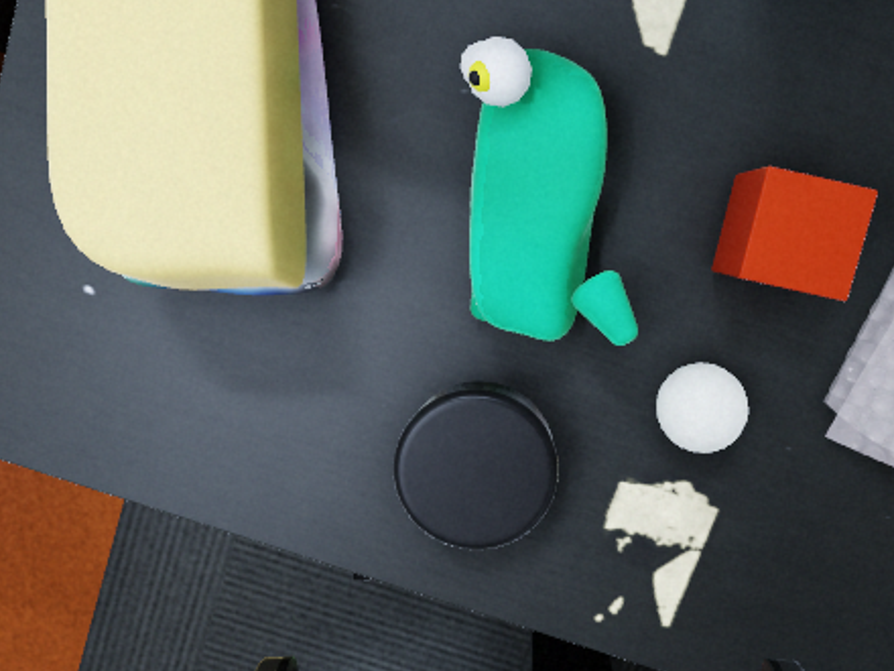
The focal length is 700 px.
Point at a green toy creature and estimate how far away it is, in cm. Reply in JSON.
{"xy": [559, 188], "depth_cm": 26.2}
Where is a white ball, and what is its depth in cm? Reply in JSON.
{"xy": [716, 417], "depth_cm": 28.8}
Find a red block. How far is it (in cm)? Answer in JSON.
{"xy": [758, 238], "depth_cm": 27.2}
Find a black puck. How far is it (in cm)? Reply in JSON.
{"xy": [464, 444], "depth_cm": 29.8}
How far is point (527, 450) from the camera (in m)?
0.298
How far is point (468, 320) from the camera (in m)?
0.322
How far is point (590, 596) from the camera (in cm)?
34.1
